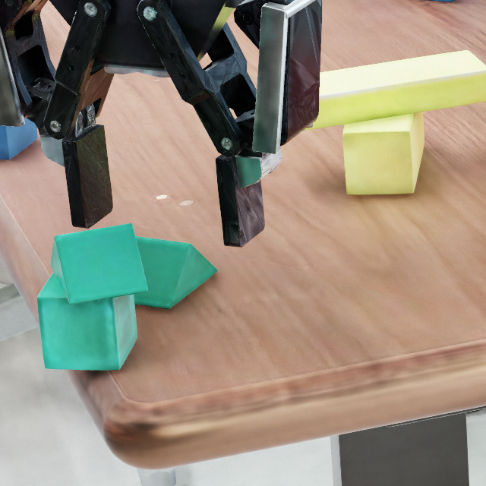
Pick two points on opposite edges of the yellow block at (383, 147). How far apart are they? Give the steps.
Real span ≈ 3.2 cm
Edges: (382, 118), (387, 194)
Span in pixels = √((387 − 382)² + (194 − 118)²) = 76 px
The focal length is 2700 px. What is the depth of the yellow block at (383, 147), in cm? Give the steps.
Depth = focal length × real span ÷ span in pixels = 2700 × 3.2 ÷ 76 = 113.7 cm
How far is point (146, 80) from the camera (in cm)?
130.4
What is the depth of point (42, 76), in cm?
107.5
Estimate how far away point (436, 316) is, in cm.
101.4
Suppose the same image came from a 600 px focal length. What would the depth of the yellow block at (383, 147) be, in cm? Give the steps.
Depth = focal length × real span ÷ span in pixels = 600 × 3.2 ÷ 76 = 25.3 cm
